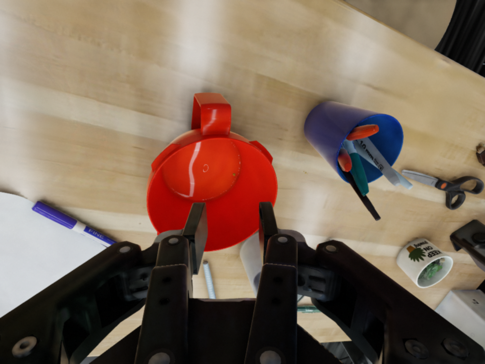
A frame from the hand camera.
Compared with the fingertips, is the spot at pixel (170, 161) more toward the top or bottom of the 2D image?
Top.
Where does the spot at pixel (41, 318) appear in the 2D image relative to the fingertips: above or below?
Below.
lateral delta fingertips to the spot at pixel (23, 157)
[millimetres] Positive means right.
-223
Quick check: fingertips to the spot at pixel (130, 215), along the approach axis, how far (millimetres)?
185
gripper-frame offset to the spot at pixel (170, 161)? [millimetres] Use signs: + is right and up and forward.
(-81, -27, 187)
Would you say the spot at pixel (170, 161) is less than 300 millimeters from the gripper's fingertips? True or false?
True.
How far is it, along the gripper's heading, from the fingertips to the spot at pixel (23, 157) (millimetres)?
147
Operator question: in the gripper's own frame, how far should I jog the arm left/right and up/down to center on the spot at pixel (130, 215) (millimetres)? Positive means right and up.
(-138, -99)
